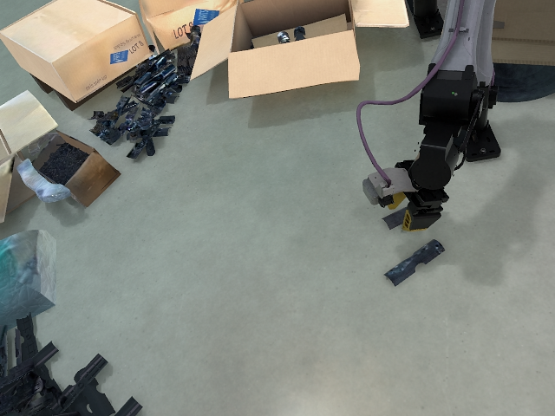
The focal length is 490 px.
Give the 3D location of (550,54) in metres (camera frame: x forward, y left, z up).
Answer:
(1.008, -0.563, 0.318)

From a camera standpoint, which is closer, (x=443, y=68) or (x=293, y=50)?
(x=443, y=68)

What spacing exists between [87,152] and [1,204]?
24.1cm

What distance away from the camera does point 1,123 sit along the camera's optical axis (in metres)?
1.316

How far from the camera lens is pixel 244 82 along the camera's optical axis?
1193mm

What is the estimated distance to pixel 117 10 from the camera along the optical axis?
1411mm

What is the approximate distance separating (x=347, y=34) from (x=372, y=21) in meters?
0.072

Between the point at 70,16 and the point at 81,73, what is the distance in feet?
0.754

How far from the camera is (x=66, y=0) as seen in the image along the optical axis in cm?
154.2

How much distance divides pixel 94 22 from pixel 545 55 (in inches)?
45.82

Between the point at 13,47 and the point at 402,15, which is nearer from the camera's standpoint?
the point at 402,15

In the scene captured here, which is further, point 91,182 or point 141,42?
point 141,42

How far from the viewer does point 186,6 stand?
148.8 centimetres

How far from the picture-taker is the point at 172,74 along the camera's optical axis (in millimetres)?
1420

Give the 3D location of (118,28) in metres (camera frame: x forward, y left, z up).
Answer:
(1.350, 0.440, 0.498)

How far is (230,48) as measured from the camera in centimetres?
125.4

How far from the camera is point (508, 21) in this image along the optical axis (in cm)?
109.0
